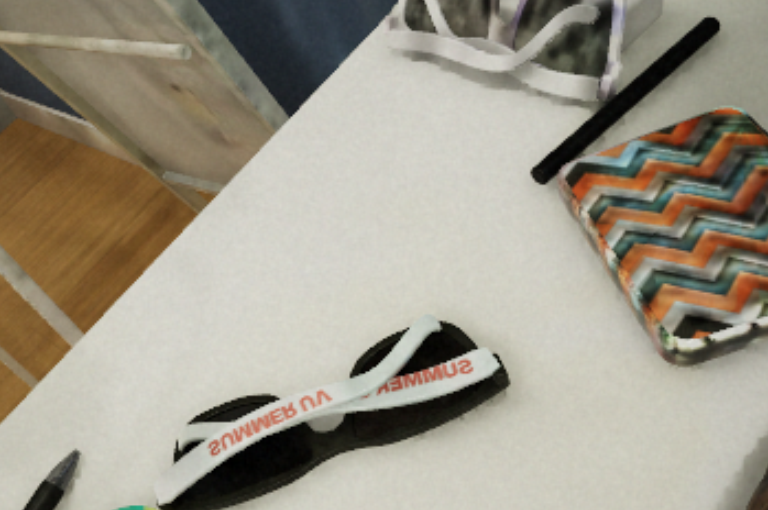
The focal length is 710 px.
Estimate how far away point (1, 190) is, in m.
1.953
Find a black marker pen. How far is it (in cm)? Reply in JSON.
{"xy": [568, 154], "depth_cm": 33.0}
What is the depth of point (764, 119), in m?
0.315
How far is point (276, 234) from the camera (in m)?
0.377
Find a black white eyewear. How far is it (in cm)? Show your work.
Location: (249, 456)
Opposite edges: (155, 492), (485, 347)
Apparent size = sqrt((485 - 155)**2 + (492 - 347)**2) = 360 px
Physical size ~ 13.9 cm
Depth = focal length * physical size / apparent size = 710 * 13.9 / 360 = 27.4 cm
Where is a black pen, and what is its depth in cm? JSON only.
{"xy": [64, 469], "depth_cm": 31.8}
